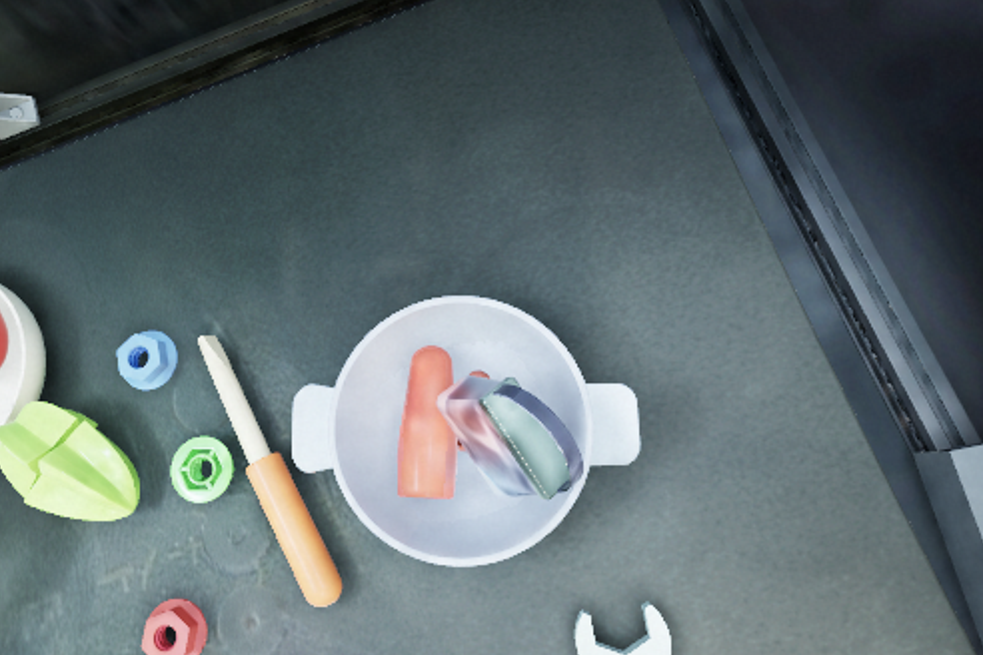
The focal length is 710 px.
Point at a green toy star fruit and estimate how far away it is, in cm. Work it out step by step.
Position in the image: (110, 490)
Edges: (42, 457), (139, 496)
Span in pixels = √((139 − 42)² + (496 − 457)²) = 105 px
Physical span ≈ 5.3 cm
Distance = focal length × physical span ÷ span in pixels = 710 × 5.3 ÷ 105 = 35.8 cm
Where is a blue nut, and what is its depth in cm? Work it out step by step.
Position in the image: (164, 366)
Edges: (147, 331), (147, 389)
Span in pixels = 389 − 331 = 58 px
Physical span ≈ 3.3 cm
Distance = focal length × physical span ÷ span in pixels = 710 × 3.3 ÷ 58 = 40.4 cm
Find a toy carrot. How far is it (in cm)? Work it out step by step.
Position in the image: (426, 472)
Edges: (427, 345), (427, 497)
Span in pixels = 497 − 345 = 152 px
Physical span ≈ 7.3 cm
Distance = focal length × physical span ÷ span in pixels = 710 × 7.3 ÷ 152 = 34.1 cm
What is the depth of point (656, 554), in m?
0.34
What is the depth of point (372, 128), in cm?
41.5
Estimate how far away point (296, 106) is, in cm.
42.5
